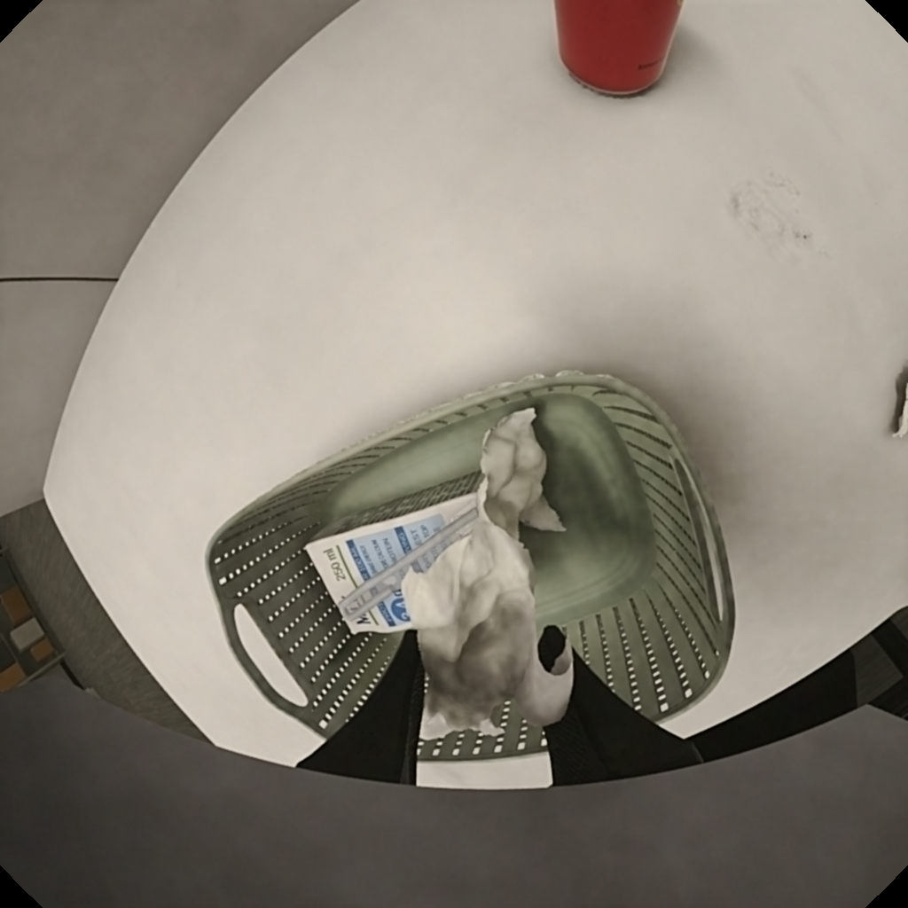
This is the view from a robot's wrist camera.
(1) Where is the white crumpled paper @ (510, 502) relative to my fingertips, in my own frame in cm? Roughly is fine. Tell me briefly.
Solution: 2 centimeters to the right, 3 centimeters up and 6 centimeters forward, relative to the hand.
